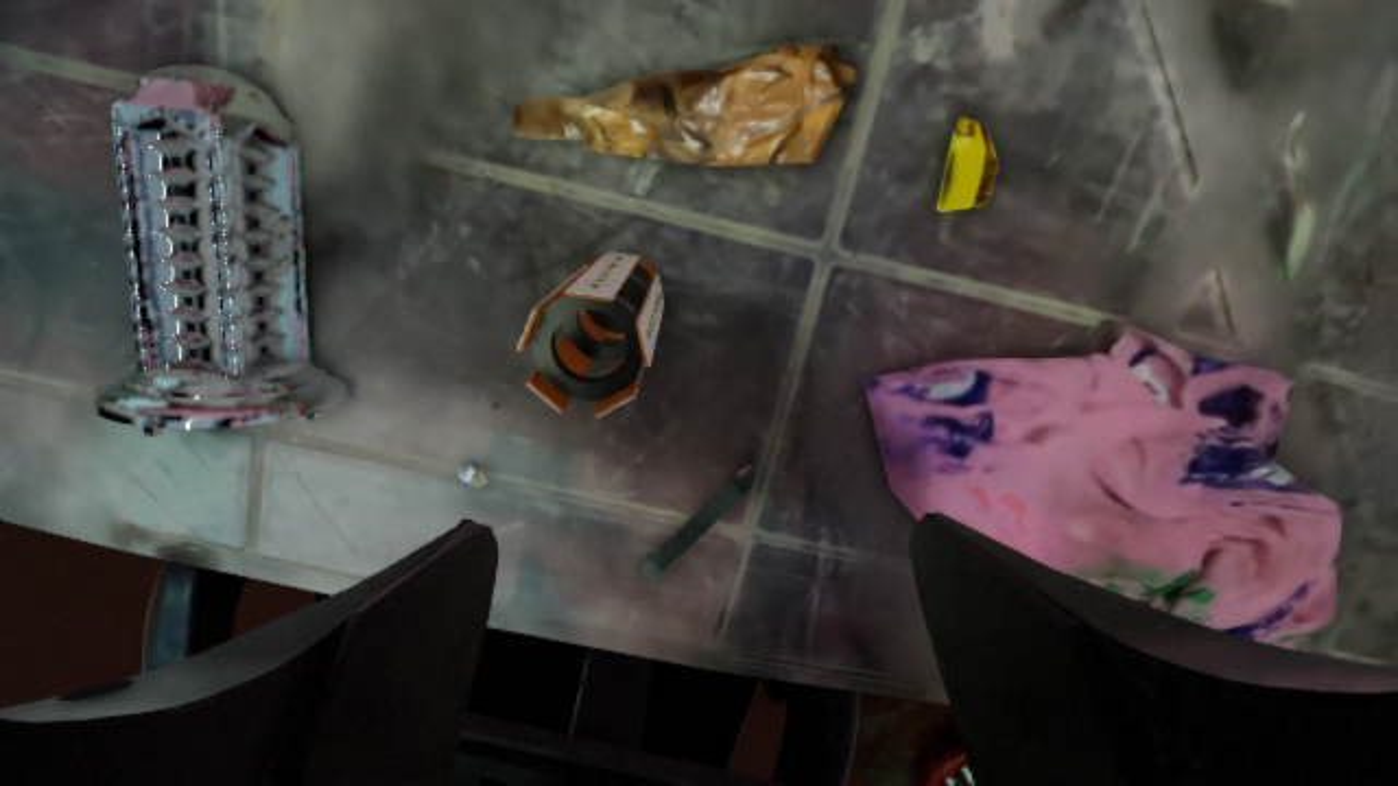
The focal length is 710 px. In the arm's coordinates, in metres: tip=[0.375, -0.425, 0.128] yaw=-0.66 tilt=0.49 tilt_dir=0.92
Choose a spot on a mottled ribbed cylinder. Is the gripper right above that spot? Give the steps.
Mottled ribbed cylinder: at (243, 125)
Spot straight below the gripper: (696, 322)
Offset right in the picture: about -0.172 m
Offset up in the picture: about 0.086 m
Picture right, in the arm's axes = (cos(yaw), sin(yaw)) = (cos(-0.66), sin(-0.66)) = (0.790, -0.613)
Picture up, in the arm's axes = (-sin(yaw), cos(yaw)) = (0.613, 0.790)
Move = offset right * picture right + offset up * picture up = -0.172 * (0.790, -0.613) + 0.086 * (0.613, 0.790) = (-0.083, 0.173) m
New position = tip + move = (0.375, -0.425) + (-0.083, 0.173) = (0.292, -0.252) m
Distance to move = sqrt((-0.083)^2 + 0.173^2) = 0.192 m
Lined up (within 0.02 m)? 0.192 >= 0.02, so no
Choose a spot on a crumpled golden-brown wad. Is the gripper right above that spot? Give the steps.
Crumpled golden-brown wad: at (800, 81)
Spot straight below the gripper: (696, 322)
Offset right in the picture: about 0.043 m
Offset up in the picture: about 0.098 m
Picture right, in the arm's axes = (cos(yaw), sin(yaw)) = (cos(-0.66), sin(-0.66)) = (0.790, -0.613)
Picture up, in the arm's axes = (-sin(yaw), cos(yaw)) = (0.613, 0.790)
Move = offset right * picture right + offset up * picture up = 0.043 * (0.790, -0.613) + 0.098 * (0.613, 0.790) = (0.094, 0.051) m
New position = tip + move = (0.375, -0.425) + (0.094, 0.051) = (0.469, -0.374) m
Distance to move = sqrt(0.094^2 + 0.051^2) = 0.107 m
Lined up (within 0.02 m)? 0.107 >= 0.02, so no
